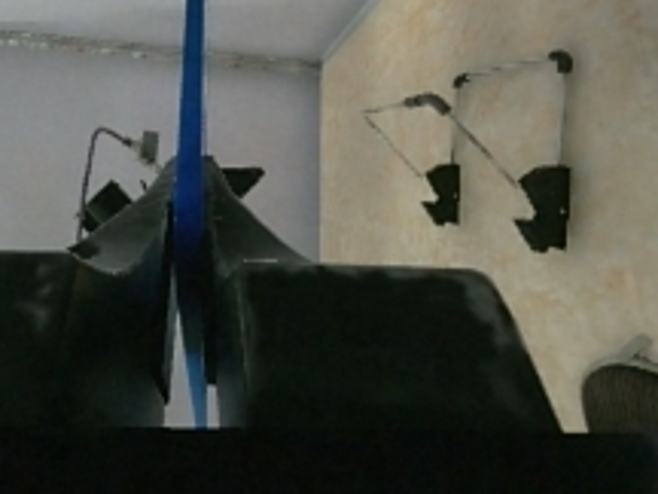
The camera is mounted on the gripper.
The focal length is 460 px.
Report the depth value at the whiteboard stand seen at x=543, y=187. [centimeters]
43.8 centimeters
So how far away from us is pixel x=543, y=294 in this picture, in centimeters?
48.9 centimeters
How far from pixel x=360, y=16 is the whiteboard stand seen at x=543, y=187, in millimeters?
566 millimeters
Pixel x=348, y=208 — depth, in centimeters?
90.5 centimeters
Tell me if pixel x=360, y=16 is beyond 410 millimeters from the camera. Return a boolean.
True
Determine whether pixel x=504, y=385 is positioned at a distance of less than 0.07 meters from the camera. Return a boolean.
True
